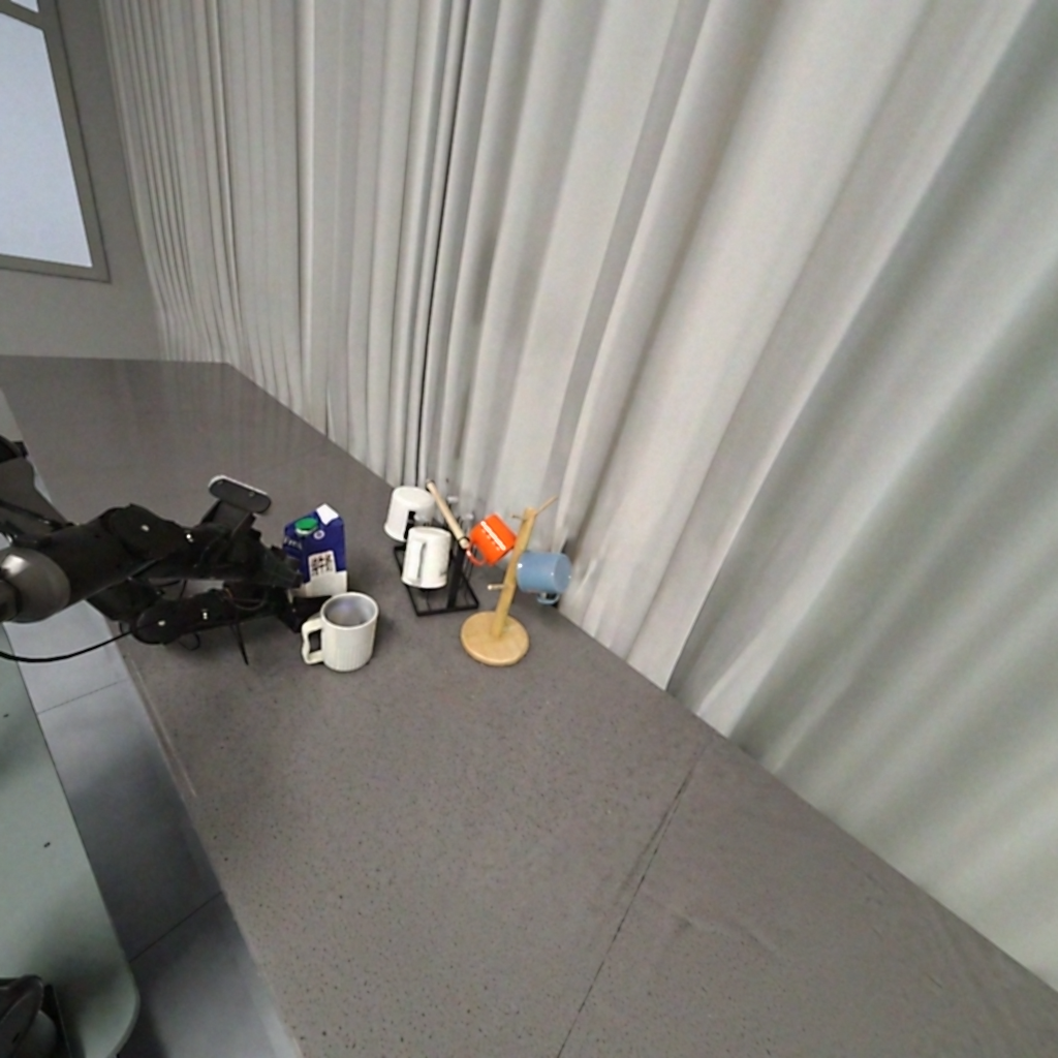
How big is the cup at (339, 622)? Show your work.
Real span ≈ 11.7 cm
Endpoints: (333, 668), (343, 594)
Span in pixels = sqrt((343 - 333)^2 + (668 - 594)^2) = 75 px
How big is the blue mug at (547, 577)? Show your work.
Real span ≈ 9.1 cm
Endpoints: (516, 573), (570, 580)
Span in pixels = sqrt((570 - 516)^2 + (580 - 573)^2) = 54 px
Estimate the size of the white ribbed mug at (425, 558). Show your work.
Real span ≈ 11.2 cm
Endpoints: (423, 586), (429, 528)
Span in pixels = sqrt((429 - 423)^2 + (586 - 528)^2) = 58 px
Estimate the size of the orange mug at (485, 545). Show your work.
Real span ≈ 8.4 cm
Endpoints: (471, 559), (507, 525)
Span in pixels = sqrt((507 - 471)^2 + (559 - 525)^2) = 50 px
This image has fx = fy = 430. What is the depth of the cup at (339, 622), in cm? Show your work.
Distance = focal length * real span / span in pixels = 430 * 11.7 / 75 = 67.1 cm
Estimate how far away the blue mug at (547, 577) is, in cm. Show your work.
Distance = focal length * real span / span in pixels = 430 * 9.1 / 54 = 72.5 cm
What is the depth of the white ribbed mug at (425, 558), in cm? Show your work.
Distance = focal length * real span / span in pixels = 430 * 11.2 / 58 = 83.0 cm
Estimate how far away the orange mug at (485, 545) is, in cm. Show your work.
Distance = focal length * real span / span in pixels = 430 * 8.4 / 50 = 72.2 cm
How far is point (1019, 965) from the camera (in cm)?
56.8
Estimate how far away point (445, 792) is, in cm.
57.4
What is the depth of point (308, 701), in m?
0.635
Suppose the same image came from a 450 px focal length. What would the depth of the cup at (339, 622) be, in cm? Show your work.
Distance = focal length * real span / span in pixels = 450 * 11.7 / 75 = 70.2 cm
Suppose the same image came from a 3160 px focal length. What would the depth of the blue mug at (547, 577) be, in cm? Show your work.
Distance = focal length * real span / span in pixels = 3160 * 9.1 / 54 = 532.5 cm
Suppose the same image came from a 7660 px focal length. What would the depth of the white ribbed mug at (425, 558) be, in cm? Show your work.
Distance = focal length * real span / span in pixels = 7660 * 11.2 / 58 = 1479.2 cm
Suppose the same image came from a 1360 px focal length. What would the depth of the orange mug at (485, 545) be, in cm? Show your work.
Distance = focal length * real span / span in pixels = 1360 * 8.4 / 50 = 228.5 cm
